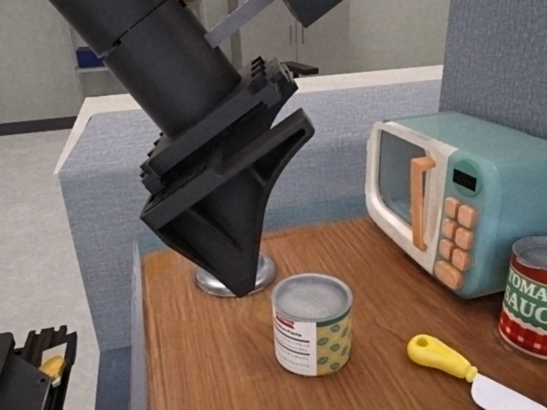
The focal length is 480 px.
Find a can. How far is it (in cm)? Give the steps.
Position in the image: (318, 342)
Edges: (274, 341), (350, 340)
Apparent size = √((350 − 274)² + (341 − 340)²) = 76 px
True size ≈ 6.2 cm
Depth = focal length × true size / apparent size = 480 × 6.2 / 76 = 39.2 cm
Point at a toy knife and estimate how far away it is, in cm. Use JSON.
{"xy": [482, 392], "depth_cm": 35.5}
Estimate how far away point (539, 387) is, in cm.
36.5
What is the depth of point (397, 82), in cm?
160.3
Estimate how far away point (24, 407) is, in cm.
41.3
